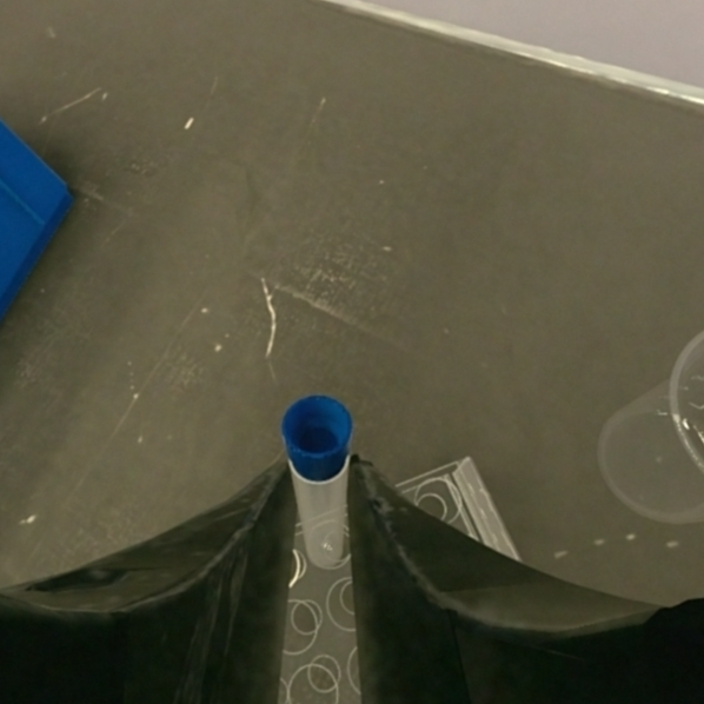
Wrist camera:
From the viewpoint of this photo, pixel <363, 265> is 23.8 cm away.
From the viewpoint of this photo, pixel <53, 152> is 28.2 cm away.
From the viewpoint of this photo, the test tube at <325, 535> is 12.3 cm away.
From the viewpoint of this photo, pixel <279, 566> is 9.0 cm away.
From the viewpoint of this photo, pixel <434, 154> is 26.1 cm away.
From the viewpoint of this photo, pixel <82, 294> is 24.3 cm away.
